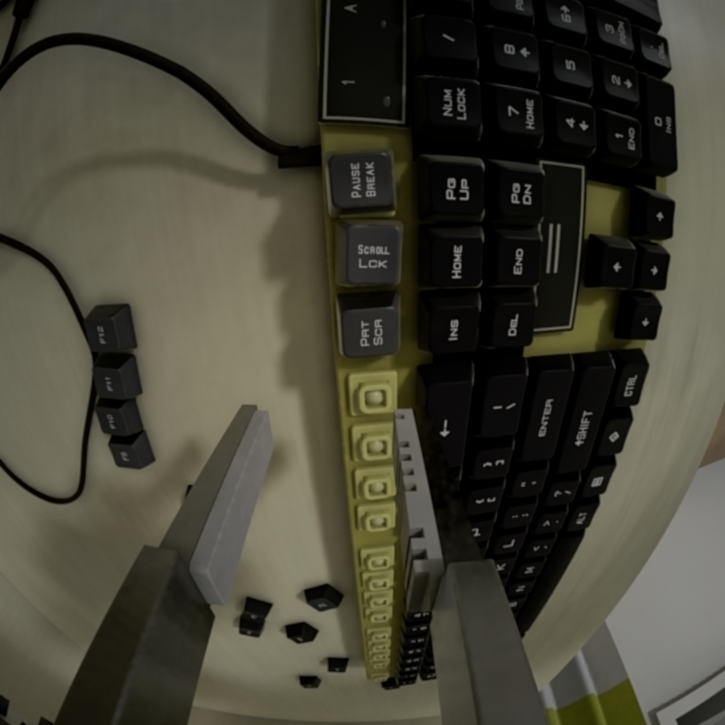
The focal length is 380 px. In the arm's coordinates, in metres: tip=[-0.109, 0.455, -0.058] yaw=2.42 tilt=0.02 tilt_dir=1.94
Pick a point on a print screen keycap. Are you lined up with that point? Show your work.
Print screen keycap: at (361, 335)
Spot straight below the gripper: (338, 369)
Error right in the image: about 0.007 m
Error up in the image: about 0.014 m
Image right, in the arm's axes = (cos(yaw), sin(yaw)) = (cos(2.42), sin(2.42)) = (-0.751, 0.661)
Image up, in the arm's axes = (-sin(yaw), cos(yaw)) = (-0.661, -0.751)
Move = error right * image right + error up * image up = 0.007 * (-0.751, 0.661) + 0.014 * (-0.661, -0.751) = (-0.015, -0.006) m
New position = tip + move = (-0.109, 0.455) + (-0.015, -0.006) = (-0.124, 0.449) m
Length of the move = sqrt((-0.015)^2 + (-0.006)^2) = 0.016 m
Lined up (within 0.02 m)? 0.016 < 0.02, so yes
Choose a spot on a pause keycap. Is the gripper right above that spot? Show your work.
Pause keycap: at (367, 173)
Spot straight below the gripper: (338, 369)
Error right in the image: about 0.009 m
Error up in the image: about 0.055 m
Image right, in the arm's axes = (cos(yaw), sin(yaw)) = (cos(2.42), sin(2.42)) = (-0.751, 0.661)
Image up, in the arm's axes = (-sin(yaw), cos(yaw)) = (-0.661, -0.751)
Move = error right * image right + error up * image up = 0.009 * (-0.751, 0.661) + 0.055 * (-0.661, -0.751) = (-0.043, -0.035) m
New position = tip + move = (-0.109, 0.455) + (-0.043, -0.035) = (-0.152, 0.420) m
Length of the move = sqrt((-0.043)^2 + (-0.035)^2) = 0.055 m
Lined up (within 0.02 m)? 0.055 >= 0.02, so no
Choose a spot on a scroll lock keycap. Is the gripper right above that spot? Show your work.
Scroll lock keycap: at (365, 249)
Spot straight below the gripper: (338, 369)
Error right in the image: about 0.008 m
Error up in the image: about 0.036 m
Image right, in the arm's axes = (cos(yaw), sin(yaw)) = (cos(2.42), sin(2.42)) = (-0.751, 0.661)
Image up, in the arm's axes = (-sin(yaw), cos(yaw)) = (-0.661, -0.751)
Move = error right * image right + error up * image up = 0.008 * (-0.751, 0.661) + 0.036 * (-0.661, -0.751) = (-0.030, -0.022) m
New position = tip + move = (-0.109, 0.455) + (-0.030, -0.022) = (-0.139, 0.433) m
Length of the move = sqrt((-0.030)^2 + (-0.022)^2) = 0.037 m
Lined up (within 0.02 m)? 0.037 >= 0.02, so no
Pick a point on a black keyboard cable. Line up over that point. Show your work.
Black keyboard cable: at (236, 124)
Spot straight below the gripper: (338, 369)
Error right in the image: about -0.027 m
Error up in the image: about 0.073 m
Image right, in the arm's axes = (cos(yaw), sin(yaw)) = (cos(2.42), sin(2.42)) = (-0.751, 0.661)
Image up, in the arm's axes = (-sin(yaw), cos(yaw)) = (-0.661, -0.751)
Move = error right * image right + error up * image up = -0.027 * (-0.751, 0.661) + 0.073 * (-0.661, -0.751) = (-0.028, -0.073) m
New position = tip + move = (-0.109, 0.455) + (-0.028, -0.073) = (-0.137, 0.382) m
Length of the move = sqrt((-0.028)^2 + (-0.073)^2) = 0.078 m
Lined up to begin with (within 0.02 m)? 0.078 >= 0.02, so no
